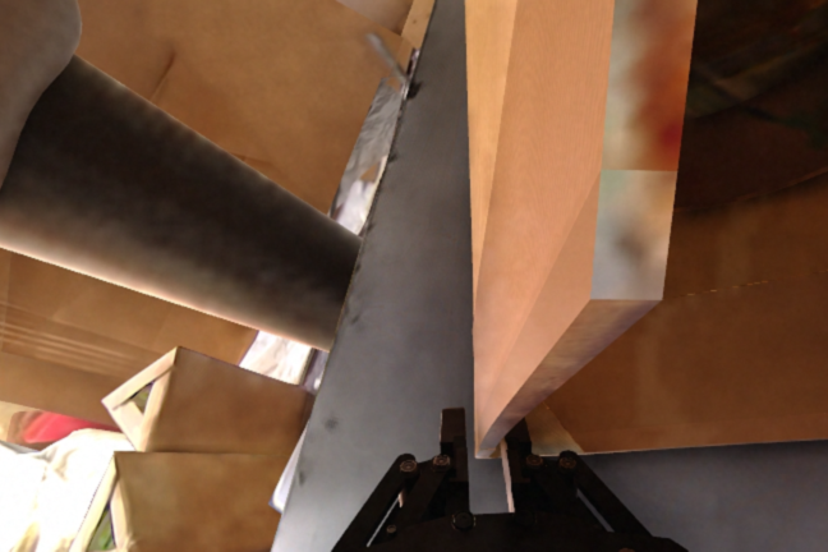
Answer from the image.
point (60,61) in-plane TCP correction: left 22.6 cm, up 12.4 cm
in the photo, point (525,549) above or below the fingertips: below
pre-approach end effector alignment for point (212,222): left 18.1 cm, up 1.9 cm
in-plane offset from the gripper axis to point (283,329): left 16.8 cm, down 10.0 cm
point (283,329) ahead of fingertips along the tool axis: 26.0 cm
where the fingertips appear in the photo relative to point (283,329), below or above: below
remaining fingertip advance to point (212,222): 19.8 cm
